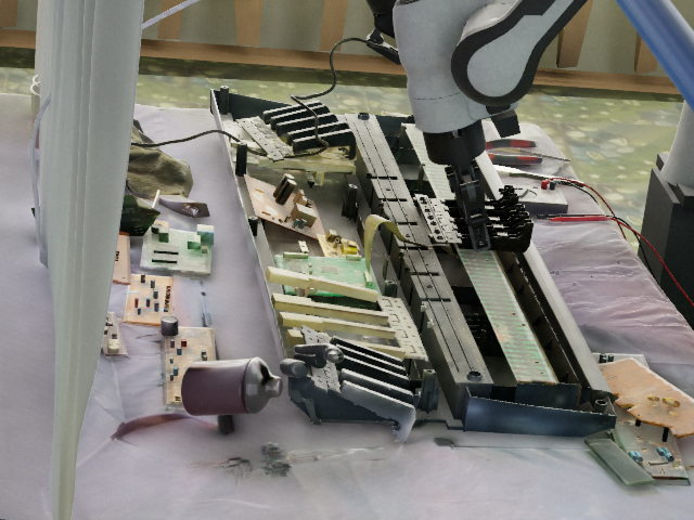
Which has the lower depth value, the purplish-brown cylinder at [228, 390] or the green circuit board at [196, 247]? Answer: The purplish-brown cylinder.
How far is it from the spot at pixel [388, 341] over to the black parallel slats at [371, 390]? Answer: Roughly 0.27 m.
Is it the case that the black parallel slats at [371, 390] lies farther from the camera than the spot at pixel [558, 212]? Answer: No.
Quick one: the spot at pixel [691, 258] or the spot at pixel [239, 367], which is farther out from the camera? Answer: The spot at pixel [691, 258].
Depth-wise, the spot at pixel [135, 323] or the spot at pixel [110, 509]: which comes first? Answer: The spot at pixel [110, 509].
